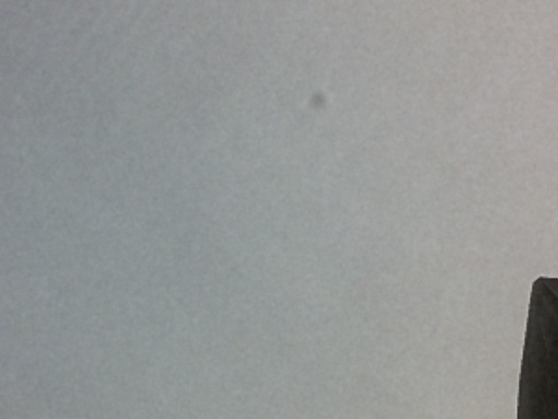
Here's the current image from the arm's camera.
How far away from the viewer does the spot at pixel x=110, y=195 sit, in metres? 0.222 metres, roughly.
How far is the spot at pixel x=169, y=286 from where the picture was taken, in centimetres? I'd estimate 21.2 centimetres.
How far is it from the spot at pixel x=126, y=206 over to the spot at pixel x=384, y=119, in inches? I get 1.6 inches.
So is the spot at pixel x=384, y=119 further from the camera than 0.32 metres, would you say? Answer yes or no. no
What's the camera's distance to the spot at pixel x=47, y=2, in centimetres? 24.1 centimetres.
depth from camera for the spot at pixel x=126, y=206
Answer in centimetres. 22.0 centimetres from the camera.
